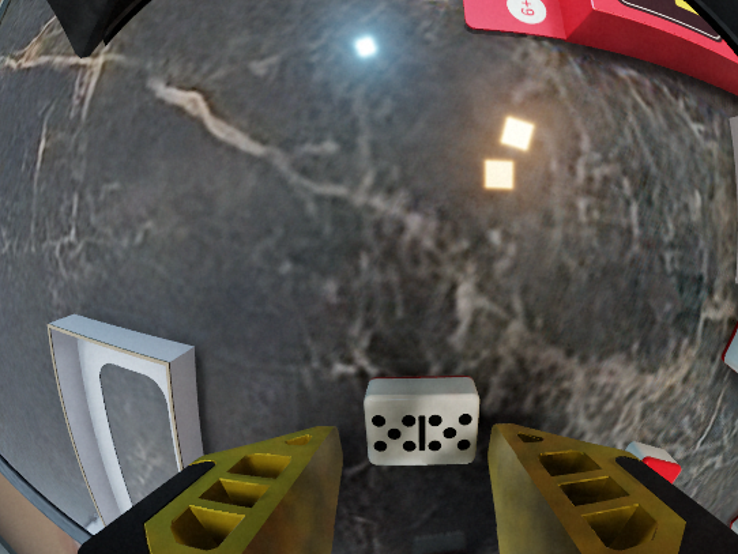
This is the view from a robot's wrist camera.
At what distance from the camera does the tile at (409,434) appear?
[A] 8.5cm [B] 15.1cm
A
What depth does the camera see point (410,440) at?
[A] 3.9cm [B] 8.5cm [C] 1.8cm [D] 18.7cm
B
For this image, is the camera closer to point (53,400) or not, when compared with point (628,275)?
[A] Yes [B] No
B
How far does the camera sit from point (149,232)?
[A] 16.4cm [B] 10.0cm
B
